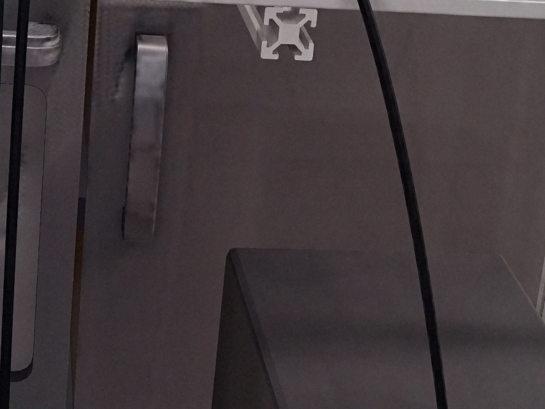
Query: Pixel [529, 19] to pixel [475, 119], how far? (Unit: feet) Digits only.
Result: 0.3
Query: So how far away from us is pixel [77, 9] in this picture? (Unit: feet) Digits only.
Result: 4.4
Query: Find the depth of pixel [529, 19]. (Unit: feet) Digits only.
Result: 4.6
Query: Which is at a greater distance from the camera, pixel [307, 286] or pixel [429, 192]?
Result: pixel [429, 192]
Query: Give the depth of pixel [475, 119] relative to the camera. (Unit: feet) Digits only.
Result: 4.6
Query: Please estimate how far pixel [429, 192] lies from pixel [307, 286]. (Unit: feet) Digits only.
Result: 1.4
